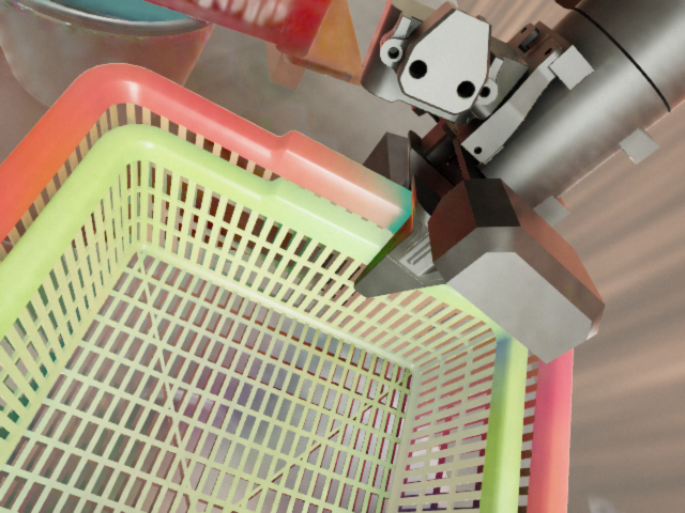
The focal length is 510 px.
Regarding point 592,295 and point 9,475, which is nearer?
point 592,295

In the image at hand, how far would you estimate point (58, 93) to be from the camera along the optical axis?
1.796 feet

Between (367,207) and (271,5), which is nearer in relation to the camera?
(367,207)

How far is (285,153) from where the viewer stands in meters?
0.240

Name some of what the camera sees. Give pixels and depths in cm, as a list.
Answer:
- green plastic basket [56,226]: 20.2 cm
- red plastic basket [361,195]: 24.9 cm

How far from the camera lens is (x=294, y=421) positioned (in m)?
0.456

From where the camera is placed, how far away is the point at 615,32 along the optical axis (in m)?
0.183

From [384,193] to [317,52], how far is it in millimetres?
415

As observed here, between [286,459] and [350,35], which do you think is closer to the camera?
[286,459]

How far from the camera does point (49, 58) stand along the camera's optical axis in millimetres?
494

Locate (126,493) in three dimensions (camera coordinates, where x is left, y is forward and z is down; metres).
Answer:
(0.101, 0.240, 0.111)

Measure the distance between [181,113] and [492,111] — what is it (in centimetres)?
13.8

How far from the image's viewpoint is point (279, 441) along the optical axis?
0.910ft

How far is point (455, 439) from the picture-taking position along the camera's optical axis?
0.267 metres

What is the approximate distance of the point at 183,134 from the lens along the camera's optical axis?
0.242 meters

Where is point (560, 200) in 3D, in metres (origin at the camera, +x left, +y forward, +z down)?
(-0.095, 0.224, -0.025)

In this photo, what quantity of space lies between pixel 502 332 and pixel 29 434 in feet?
0.774

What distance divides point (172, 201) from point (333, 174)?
8.5 cm
